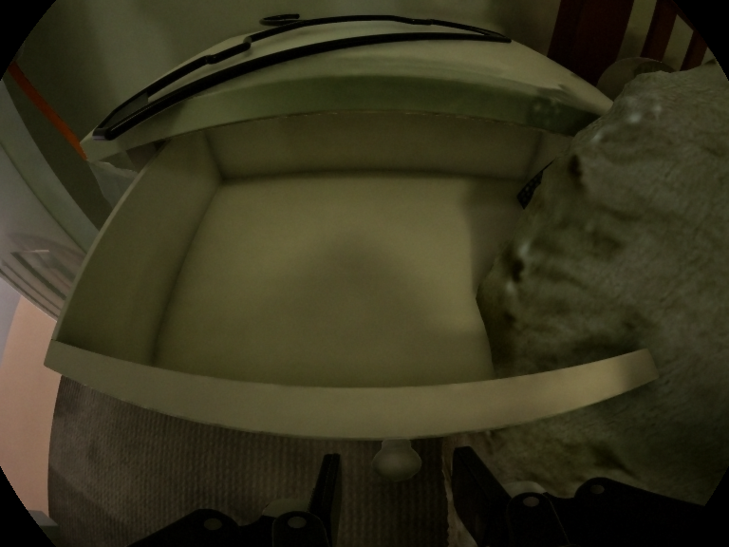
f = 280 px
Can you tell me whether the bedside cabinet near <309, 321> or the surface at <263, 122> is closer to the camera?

From the camera's viewpoint, the closer of the bedside cabinet near <309, 321> and the surface at <263, 122> is the bedside cabinet near <309, 321>.

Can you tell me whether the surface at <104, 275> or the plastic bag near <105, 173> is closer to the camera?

From the camera's viewpoint, the closer of the surface at <104, 275> and the plastic bag near <105, 173> is the surface at <104, 275>.

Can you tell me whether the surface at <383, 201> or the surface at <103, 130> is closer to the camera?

From the camera's viewpoint, the closer of the surface at <383, 201> and the surface at <103, 130> is the surface at <103, 130>.

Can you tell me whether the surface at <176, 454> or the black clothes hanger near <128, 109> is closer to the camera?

From the camera's viewpoint, the closer of the surface at <176, 454> and the black clothes hanger near <128, 109> is the black clothes hanger near <128, 109>.

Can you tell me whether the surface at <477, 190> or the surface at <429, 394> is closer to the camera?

From the camera's viewpoint, the closer of the surface at <477, 190> and the surface at <429, 394> is the surface at <429, 394>.

